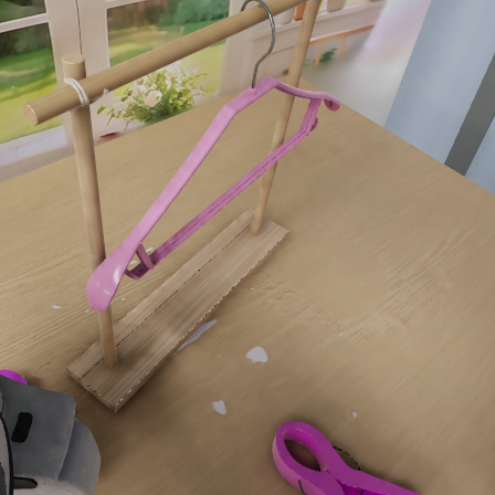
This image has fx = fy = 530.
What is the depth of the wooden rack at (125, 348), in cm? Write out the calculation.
Actual span ≈ 31.3 cm
Edges: (82, 385), (267, 201)
Span in pixels = √((267 - 82)² + (385 - 201)²) = 261 px
Depth = focal length · actual span / span in pixels = 530 · 31.3 / 261 = 63.6 cm
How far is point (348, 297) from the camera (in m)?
0.698
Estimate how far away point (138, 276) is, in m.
0.474
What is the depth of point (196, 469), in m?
0.526
